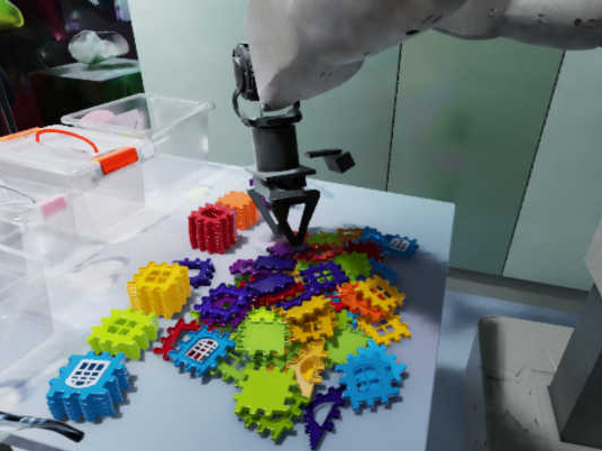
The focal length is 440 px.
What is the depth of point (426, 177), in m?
1.272
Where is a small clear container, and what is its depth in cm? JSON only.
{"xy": [54, 227], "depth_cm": 56.1}
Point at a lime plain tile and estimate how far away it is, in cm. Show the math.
Location: (267, 390)
Edges: (242, 390), (292, 394)
Size in the image = √((292 - 242)² + (394 - 390)²) = 50 px
Actual size ≈ 4.7 cm
Depth = focal length × actual size / size in the image = 440 × 4.7 / 50 = 41.4 cm
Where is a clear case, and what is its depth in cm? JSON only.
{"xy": [108, 190], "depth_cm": 62.9}
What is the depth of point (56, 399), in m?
0.376
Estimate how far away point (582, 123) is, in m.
1.108
